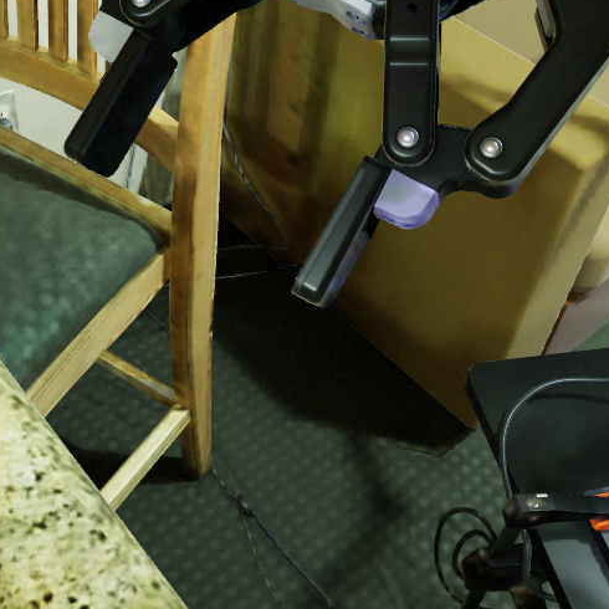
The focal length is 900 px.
depth order the spot at (408, 218) vs the wooden chair at (66, 241) - farther: wooden chair at (66, 241)
depth of the spot at (428, 548) (metres): 1.54
the spot at (184, 231) z-depth (metres): 1.08
more remote of the spot at (138, 501) and the spot at (59, 476): spot at (138, 501)
the spot at (116, 459) camera depth (metres): 1.58
range the spot at (428, 548) to the wooden chair at (66, 241) (metres): 0.84
sensor-to-spot at (201, 462) distance (metres): 1.53
measured distance the spot at (59, 476) to the spot at (201, 462) (metres): 1.09
